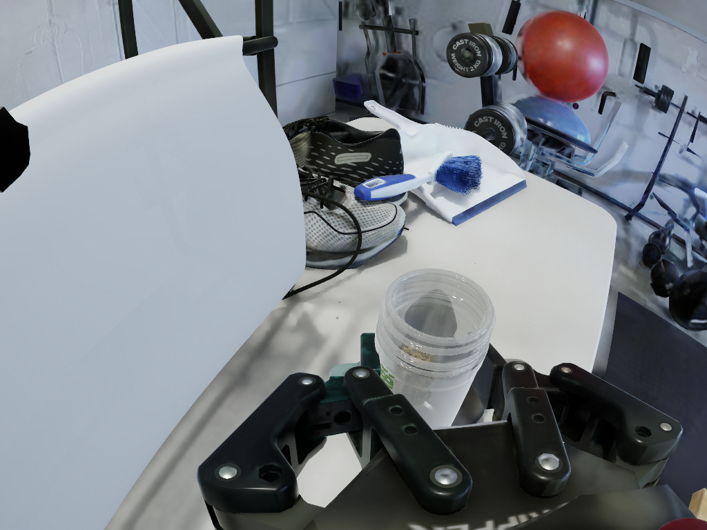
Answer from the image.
Q: Give me the range from the camera to the spot at x=319, y=498. Answer in centimeters.
A: 21.0 cm
Q: Distance from camera: which is greater, the red exercise ball near x=576, y=61 or the blue hand brush near x=458, y=174?
A: The red exercise ball
Q: what is distance of the spot at x=253, y=425 to the camera
Answer in centimeters.
A: 8.5 cm
Q: how far is the spot at x=553, y=326 from the blue hand brush near x=458, y=174 in real life
Answer in centimeters.
A: 25.5 cm
